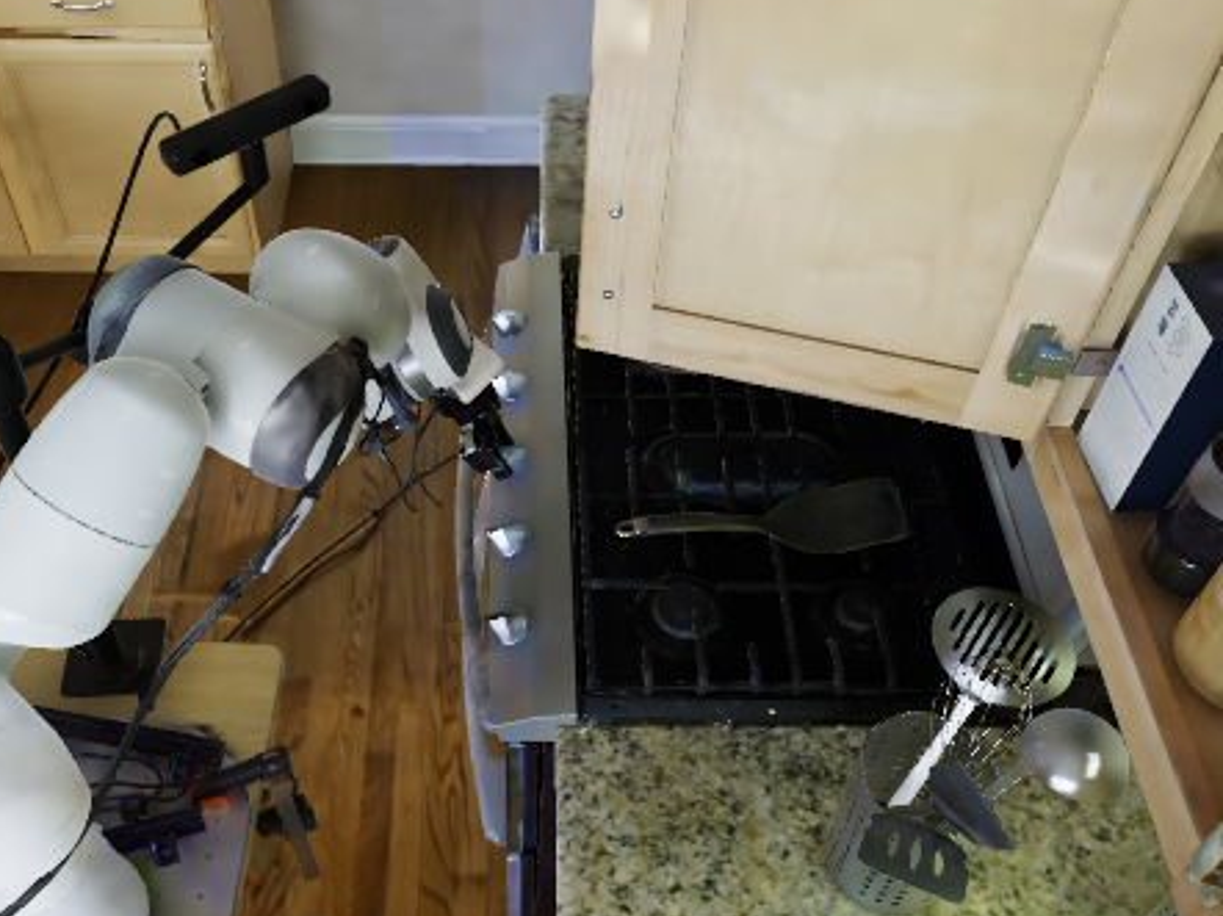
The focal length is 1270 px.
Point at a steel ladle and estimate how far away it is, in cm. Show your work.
Pixel: (1080, 751)
Opposite edges: (1055, 708), (1055, 790)
Apparent size = 790 - 708 = 82 px
Real size: about 7.1 cm
Distance from the camera = focal length * real size / apparent size = 1270 * 7.1 / 82 = 110.0 cm
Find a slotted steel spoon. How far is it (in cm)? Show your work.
Pixel: (1016, 601)
Opposite edges: (966, 589), (1014, 705)
Apparent size = sqrt((1014 - 966)^2 + (705 - 589)^2) = 126 px
Real size: about 10.9 cm
Distance from the camera = focal length * real size / apparent size = 1270 * 10.9 / 126 = 109.9 cm
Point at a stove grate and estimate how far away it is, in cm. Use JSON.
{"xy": [731, 499], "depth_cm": 152.5}
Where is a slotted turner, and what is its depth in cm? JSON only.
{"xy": [955, 853], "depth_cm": 104.4}
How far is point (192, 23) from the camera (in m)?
2.583
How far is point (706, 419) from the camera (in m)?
1.671
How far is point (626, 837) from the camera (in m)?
1.273
